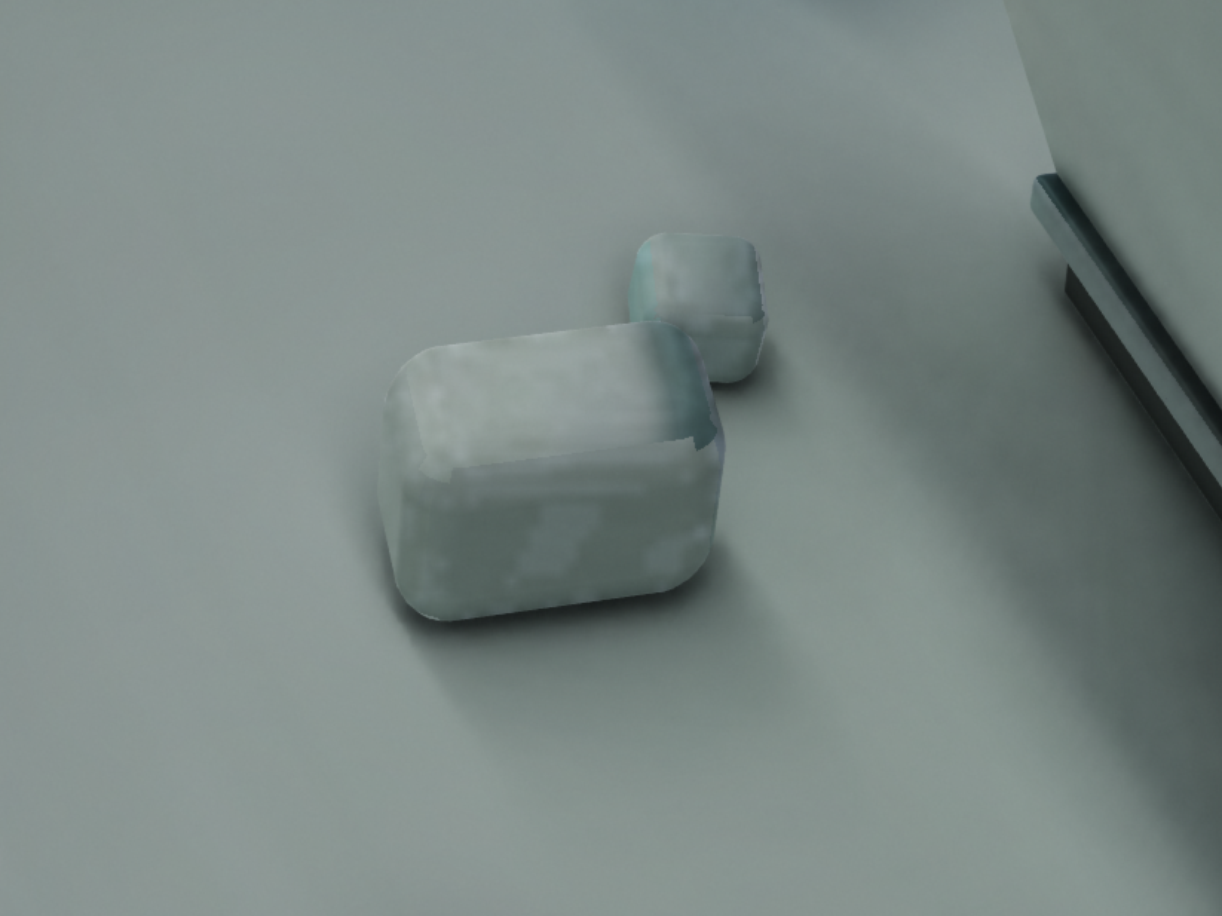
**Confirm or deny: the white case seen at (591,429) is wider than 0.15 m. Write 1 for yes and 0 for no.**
0

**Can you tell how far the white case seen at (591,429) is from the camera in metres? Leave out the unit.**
1.098

